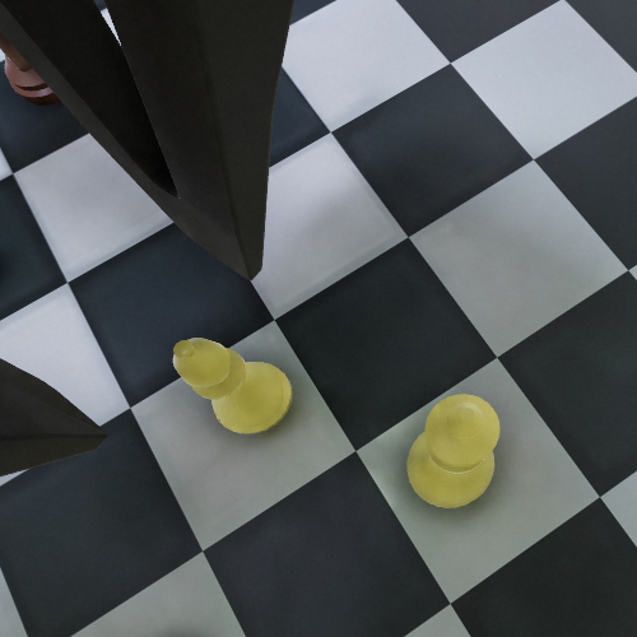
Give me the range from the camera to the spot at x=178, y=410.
11.0 centimetres
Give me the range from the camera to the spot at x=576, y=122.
12.1 centimetres
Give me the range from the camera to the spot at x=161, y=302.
12.4 centimetres
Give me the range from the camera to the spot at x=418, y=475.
8.3 centimetres
